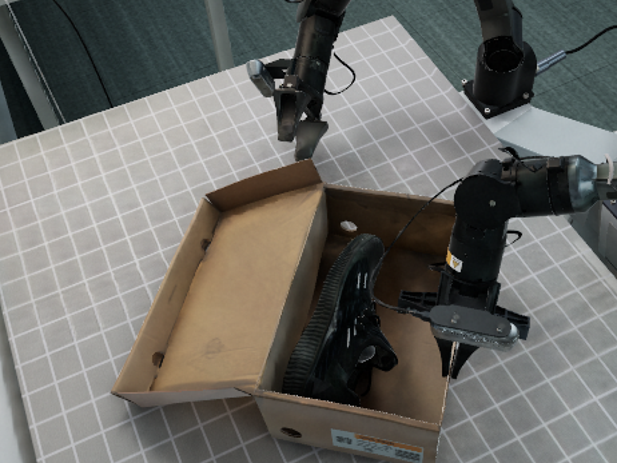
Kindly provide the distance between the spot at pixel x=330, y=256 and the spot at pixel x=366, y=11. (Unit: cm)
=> 172.4
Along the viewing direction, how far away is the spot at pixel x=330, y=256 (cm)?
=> 113.3
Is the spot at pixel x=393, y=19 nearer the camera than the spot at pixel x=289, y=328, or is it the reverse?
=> spot at pixel x=289, y=328
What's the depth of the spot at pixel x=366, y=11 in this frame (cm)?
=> 265.3
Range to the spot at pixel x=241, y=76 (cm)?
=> 138.5
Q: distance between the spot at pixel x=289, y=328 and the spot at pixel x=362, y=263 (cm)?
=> 12.8
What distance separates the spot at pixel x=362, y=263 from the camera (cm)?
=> 101.5
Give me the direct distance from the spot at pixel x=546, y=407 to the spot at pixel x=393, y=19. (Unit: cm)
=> 79.6
